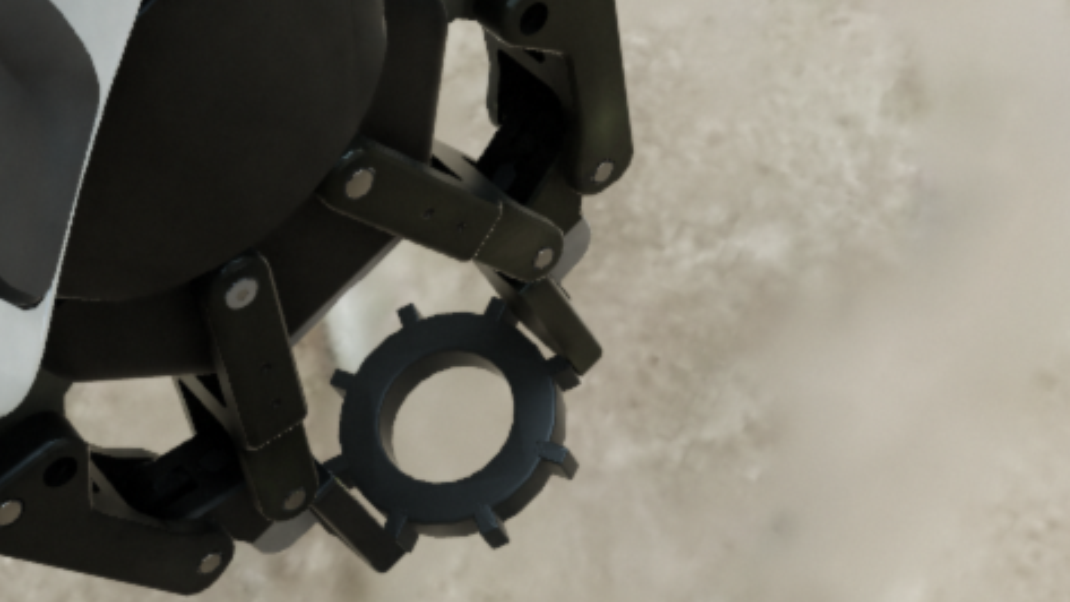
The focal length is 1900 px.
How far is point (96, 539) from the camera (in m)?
0.306
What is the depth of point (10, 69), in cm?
18.6
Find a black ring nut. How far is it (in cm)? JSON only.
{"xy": [476, 336], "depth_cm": 38.3}
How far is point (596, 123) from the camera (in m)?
0.327
